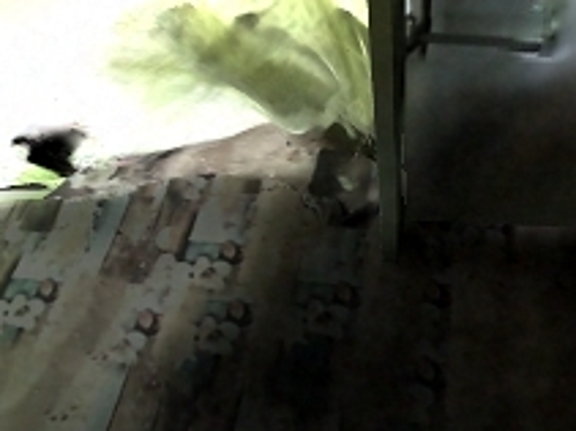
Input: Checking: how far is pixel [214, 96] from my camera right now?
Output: approximately 1.33m
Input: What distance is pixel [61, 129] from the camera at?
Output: approximately 1.46m
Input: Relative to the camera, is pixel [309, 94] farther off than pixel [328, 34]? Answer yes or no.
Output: yes
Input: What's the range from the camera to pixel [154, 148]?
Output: approximately 1.56m
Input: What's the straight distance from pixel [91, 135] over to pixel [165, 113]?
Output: approximately 0.23m
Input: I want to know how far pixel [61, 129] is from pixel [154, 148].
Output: approximately 0.24m
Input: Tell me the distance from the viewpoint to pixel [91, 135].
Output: approximately 1.49m
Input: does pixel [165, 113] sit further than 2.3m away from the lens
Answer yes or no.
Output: no
